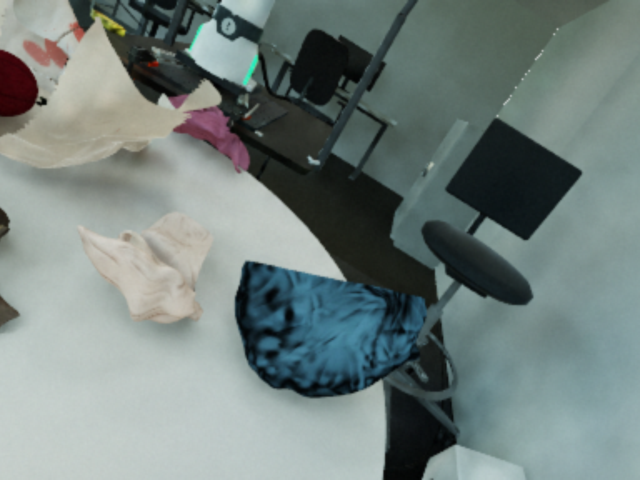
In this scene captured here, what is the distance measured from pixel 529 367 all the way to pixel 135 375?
61.11 inches

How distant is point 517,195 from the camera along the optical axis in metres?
1.586

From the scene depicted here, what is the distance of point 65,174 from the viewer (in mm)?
511

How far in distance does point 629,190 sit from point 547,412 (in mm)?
897

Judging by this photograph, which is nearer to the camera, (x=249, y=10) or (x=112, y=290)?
(x=112, y=290)

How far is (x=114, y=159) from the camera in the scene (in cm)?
60.4

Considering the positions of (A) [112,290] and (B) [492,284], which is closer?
(A) [112,290]

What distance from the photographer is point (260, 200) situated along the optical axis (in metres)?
0.753

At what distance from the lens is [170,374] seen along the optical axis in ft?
1.135

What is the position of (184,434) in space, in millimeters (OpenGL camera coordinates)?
(-97, -138, -308)

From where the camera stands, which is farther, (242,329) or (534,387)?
(534,387)

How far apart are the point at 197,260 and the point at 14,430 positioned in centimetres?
19.8

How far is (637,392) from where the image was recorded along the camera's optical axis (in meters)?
1.056

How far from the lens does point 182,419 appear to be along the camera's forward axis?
12.49 inches

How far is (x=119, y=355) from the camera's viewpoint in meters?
0.336

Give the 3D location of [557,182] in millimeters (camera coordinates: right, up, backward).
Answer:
(873, 211, -1543)

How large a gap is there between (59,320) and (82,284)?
50 mm
